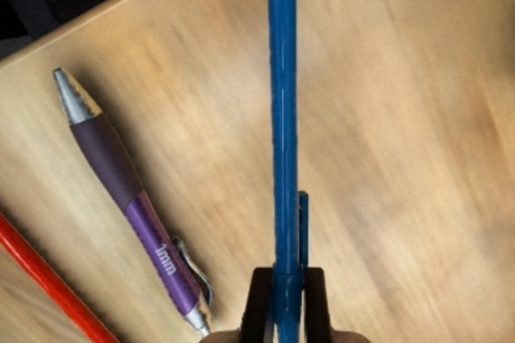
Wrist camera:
Q1. In the gripper frame, what is the left/right and up/down move toward the purple pen at [72, 99] (centimeters)? No need to be exact. Return JSON. Positive means right and down.
A1. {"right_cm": -8, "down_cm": -6}

Q2. Forward distance along the tool axis, fingertips to the purple pen at [72, 99] (centimeters)? No need to be exact. Return JSON.
A2. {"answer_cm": 3}

Q3. Looking at this photo, what's the depth of the red-orange pen at [18, 250] (centimeters)? No need to be exact. Return JSON.
A3. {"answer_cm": 18}

